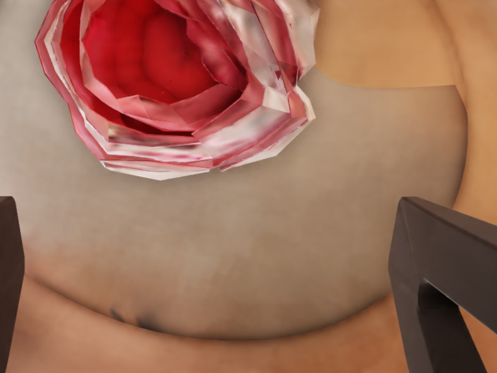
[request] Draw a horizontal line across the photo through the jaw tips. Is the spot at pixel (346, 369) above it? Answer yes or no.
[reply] No.
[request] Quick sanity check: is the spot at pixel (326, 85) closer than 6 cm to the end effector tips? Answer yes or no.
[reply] No.
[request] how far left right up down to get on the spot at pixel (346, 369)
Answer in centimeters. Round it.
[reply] 4 cm to the right, 7 cm down.
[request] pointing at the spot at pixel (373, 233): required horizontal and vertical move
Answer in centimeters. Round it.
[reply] 4 cm to the right, 4 cm down.
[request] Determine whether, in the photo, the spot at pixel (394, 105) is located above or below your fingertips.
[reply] Above.
